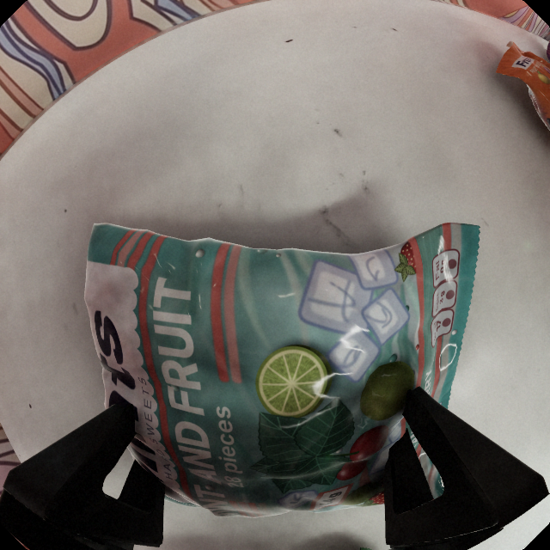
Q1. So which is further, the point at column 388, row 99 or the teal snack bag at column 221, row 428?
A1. the point at column 388, row 99

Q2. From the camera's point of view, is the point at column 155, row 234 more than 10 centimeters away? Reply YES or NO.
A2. NO

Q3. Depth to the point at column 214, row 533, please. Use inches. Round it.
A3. about 4 inches

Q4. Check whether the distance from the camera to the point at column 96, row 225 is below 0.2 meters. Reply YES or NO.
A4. YES

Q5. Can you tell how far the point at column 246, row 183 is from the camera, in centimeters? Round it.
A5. about 11 centimeters

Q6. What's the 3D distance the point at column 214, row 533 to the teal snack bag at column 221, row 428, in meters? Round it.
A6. about 0.12 meters

